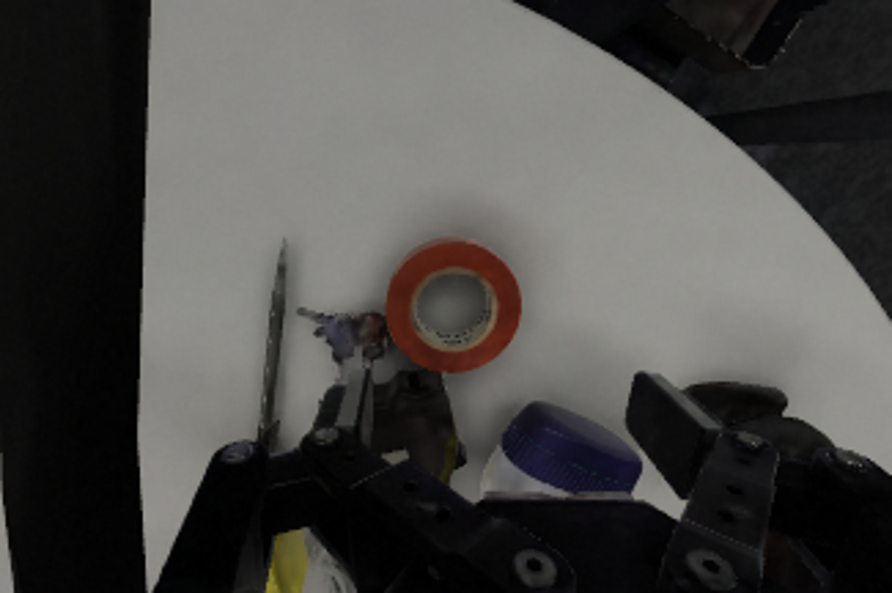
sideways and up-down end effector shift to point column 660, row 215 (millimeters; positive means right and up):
[93, 46]
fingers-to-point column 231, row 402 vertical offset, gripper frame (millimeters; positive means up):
-55
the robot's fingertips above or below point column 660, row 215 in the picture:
below
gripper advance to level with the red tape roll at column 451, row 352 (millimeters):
63
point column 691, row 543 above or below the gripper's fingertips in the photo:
below
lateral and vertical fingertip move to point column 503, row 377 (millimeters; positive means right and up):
[21, -41]
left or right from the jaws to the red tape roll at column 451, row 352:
left
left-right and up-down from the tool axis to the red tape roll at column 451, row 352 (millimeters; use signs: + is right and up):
[-10, -18]
